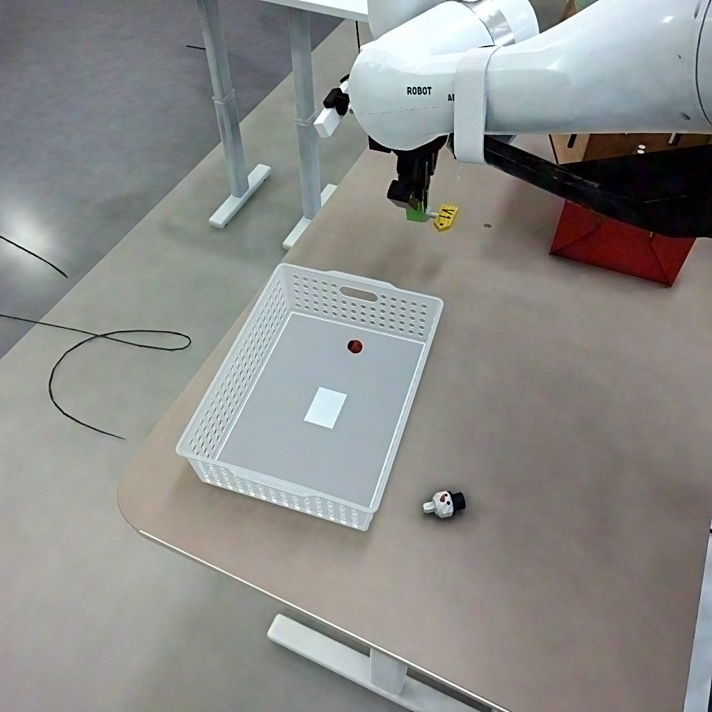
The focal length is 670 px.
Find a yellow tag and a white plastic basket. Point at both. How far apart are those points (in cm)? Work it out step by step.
Yellow tag: at (448, 217), depth ≈ 86.6 cm
White plastic basket: at (324, 398), depth ≈ 79.5 cm
Gap in the image plane ≈ 27.8 cm
Depth gap = 86.6 - 79.5 = 7.1 cm
Distance = sqrt(gap in the image plane^2 + depth gap^2) = sqrt(27.8^2 + 7.1^2) = 28.7 cm
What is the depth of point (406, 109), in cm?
53.9
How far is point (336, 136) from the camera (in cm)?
271.0
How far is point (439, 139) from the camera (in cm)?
74.9
